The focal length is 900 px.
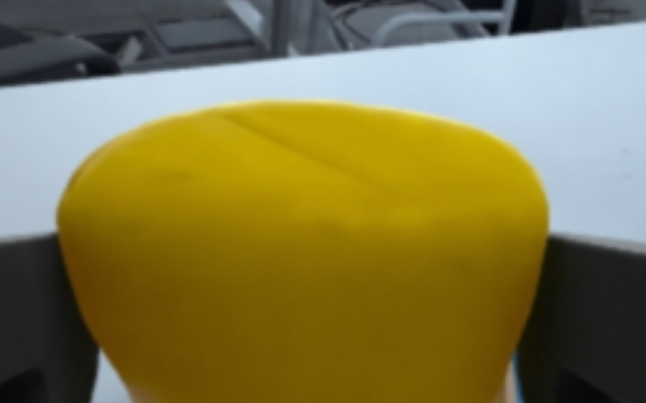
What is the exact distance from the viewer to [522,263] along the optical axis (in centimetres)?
7.1

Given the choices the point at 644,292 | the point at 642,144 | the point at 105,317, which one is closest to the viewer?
the point at 644,292

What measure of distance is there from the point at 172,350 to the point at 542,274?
0.102 ft

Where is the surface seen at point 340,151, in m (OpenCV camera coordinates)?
(0.001, -0.004, 0.073)

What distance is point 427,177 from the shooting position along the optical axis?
0.230 ft

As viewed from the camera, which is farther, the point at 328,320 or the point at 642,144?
the point at 642,144

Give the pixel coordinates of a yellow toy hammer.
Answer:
(251, 294)

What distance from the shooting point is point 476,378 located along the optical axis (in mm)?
75

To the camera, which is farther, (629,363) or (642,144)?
(642,144)

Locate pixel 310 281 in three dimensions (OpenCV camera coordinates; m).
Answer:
(-0.001, 0.006, 0.066)

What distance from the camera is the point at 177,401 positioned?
2.91 inches

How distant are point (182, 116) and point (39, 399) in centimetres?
2.6

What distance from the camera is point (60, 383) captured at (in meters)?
0.076

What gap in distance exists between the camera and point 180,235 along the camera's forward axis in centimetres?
6.7

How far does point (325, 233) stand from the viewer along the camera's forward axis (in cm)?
6.6

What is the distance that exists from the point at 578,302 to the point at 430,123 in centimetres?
2.1

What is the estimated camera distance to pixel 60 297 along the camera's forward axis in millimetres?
75

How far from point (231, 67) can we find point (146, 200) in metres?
0.486
